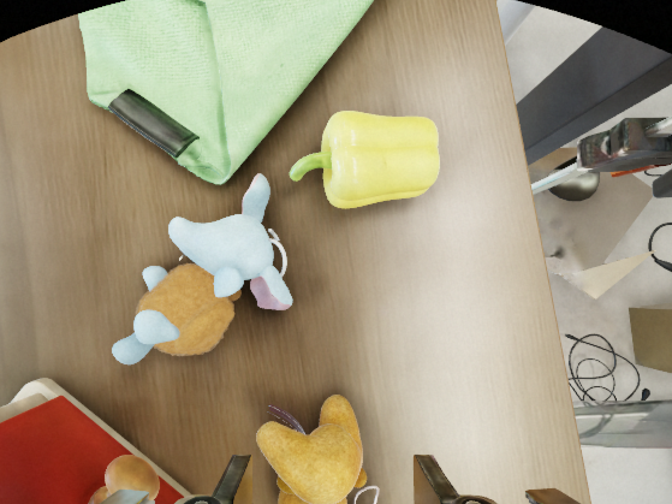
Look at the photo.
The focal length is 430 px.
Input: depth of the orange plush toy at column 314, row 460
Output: 18.8cm
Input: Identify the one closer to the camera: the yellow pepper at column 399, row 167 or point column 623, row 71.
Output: The yellow pepper at column 399, row 167
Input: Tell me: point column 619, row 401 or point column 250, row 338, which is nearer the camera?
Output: Point column 250, row 338
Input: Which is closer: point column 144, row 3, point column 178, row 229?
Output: Point column 178, row 229
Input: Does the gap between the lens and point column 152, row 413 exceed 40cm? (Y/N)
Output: N
